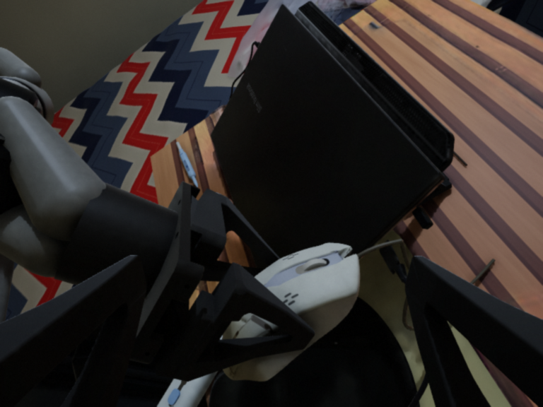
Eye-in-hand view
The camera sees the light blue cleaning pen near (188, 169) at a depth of 598 millimeters.
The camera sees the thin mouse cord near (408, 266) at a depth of 252 millimeters.
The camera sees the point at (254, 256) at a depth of 432 millimeters.
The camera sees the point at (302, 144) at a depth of 395 millimeters.
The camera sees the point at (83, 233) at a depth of 173 millimeters.
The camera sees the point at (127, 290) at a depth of 103 millimeters.
